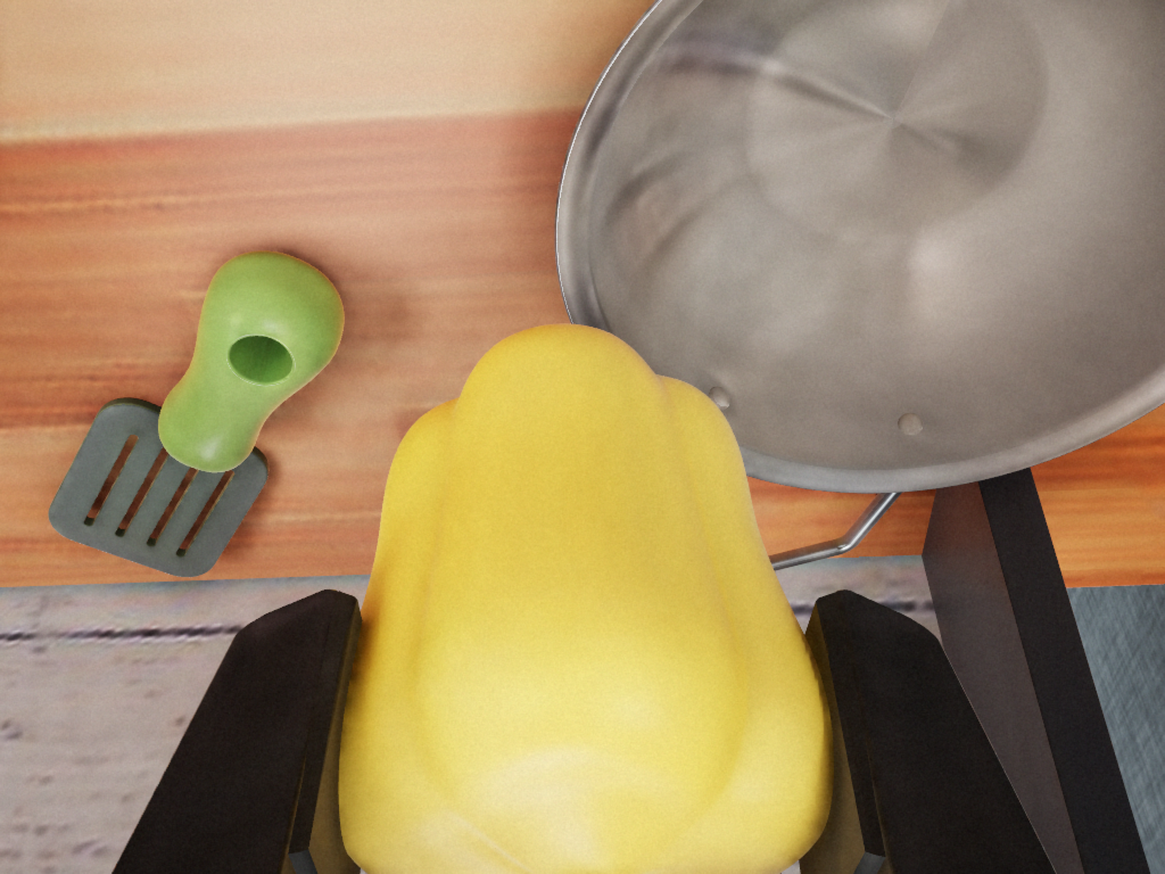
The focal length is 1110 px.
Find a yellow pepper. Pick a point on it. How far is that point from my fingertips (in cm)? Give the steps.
Where the fingertips would meet: pixel (578, 648), depth ~ 11.8 cm
Yellow pepper: pixel (553, 537), depth ~ 9.8 cm
Ahead = object depth - fingertip depth = 9.8 - 11.8 = -2.0 cm
Right of the fingertips ~ -0.2 cm
Down from the fingertips ~ -1.4 cm
Straight-line distance = sqrt(ahead**2 + right**2 + down**2) = sqrt((-2.0)**2 + (-0.2)**2 + (-1.4)**2) = 2.4 cm
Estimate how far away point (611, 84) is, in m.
0.13
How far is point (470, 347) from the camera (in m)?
0.20
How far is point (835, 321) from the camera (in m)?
0.19
